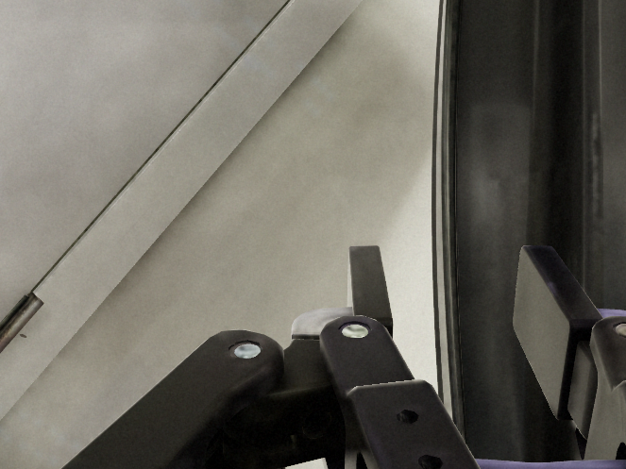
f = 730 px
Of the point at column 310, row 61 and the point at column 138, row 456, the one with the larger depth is the point at column 310, row 61.
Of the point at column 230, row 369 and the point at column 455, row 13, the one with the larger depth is the point at column 455, row 13.
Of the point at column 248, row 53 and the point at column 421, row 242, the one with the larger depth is the point at column 421, row 242.
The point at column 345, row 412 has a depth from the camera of 0.107 meters.
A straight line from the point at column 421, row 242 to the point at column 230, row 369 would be 0.712 meters long.
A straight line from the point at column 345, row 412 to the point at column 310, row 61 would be 0.532 meters long.
